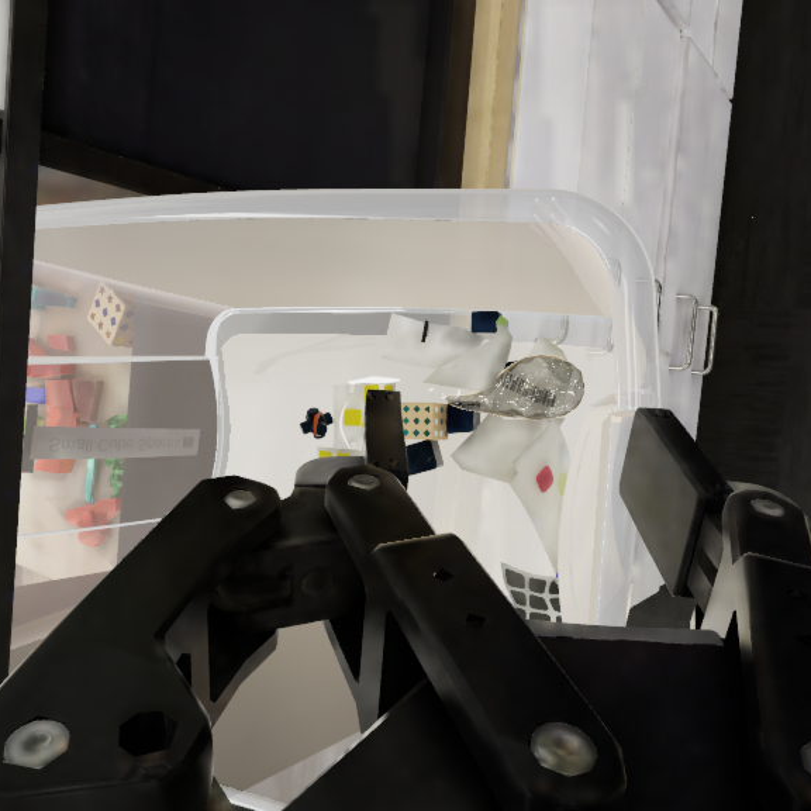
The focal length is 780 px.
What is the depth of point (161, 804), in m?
0.071
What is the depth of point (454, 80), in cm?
63.4
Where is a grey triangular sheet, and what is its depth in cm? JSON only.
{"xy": [475, 362], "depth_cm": 59.2}
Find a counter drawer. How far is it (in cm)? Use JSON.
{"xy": [659, 104], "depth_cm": 97.5}
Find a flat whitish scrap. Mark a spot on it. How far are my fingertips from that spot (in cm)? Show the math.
Where the fingertips would meet: pixel (509, 436), depth ~ 17.0 cm
Flat whitish scrap: pixel (397, 349), depth ~ 62.5 cm
Forward = object depth - fingertip depth = 62.5 - 17.0 = 45.5 cm
Right of the fingertips ~ -1.2 cm
Down from the fingertips ~ -5.1 cm
Straight-line distance = sqrt(forward**2 + right**2 + down**2) = sqrt(45.5**2 + (-1.2)**2 + (-5.1)**2) = 45.8 cm
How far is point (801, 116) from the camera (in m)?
1.269
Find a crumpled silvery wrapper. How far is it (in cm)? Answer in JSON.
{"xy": [555, 378], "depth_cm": 56.3}
